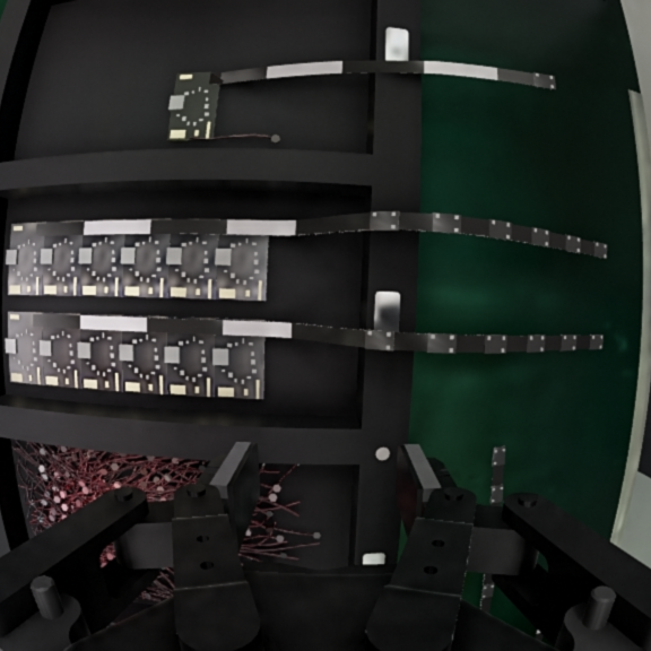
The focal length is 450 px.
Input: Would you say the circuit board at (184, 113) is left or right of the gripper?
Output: The answer is left.
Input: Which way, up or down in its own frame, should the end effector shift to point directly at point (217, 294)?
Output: Move the gripper up.
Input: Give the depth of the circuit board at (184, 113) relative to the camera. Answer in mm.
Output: Depth: 183 mm.
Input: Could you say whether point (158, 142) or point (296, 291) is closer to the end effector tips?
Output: The closer one is point (296, 291).
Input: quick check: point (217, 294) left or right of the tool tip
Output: Looks like left.
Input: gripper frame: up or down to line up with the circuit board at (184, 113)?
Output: Move up.
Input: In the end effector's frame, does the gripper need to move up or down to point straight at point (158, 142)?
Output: You'd move up.
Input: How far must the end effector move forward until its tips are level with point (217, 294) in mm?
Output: 53 mm forward.
